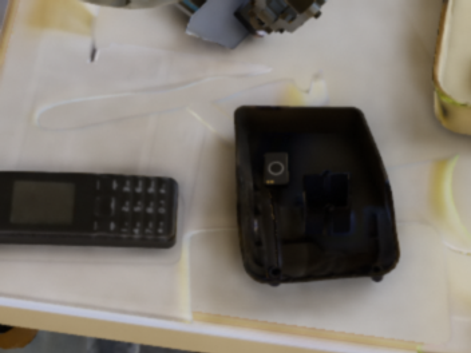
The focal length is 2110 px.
How wide is the black plastic cover from the gripper's point of view (m)? Answer: 0.10 m
Could you tell me how far apart the black keypad phone at (147, 203) and the black plastic cover at (353, 218) really are (m)? Answer: 0.13 m
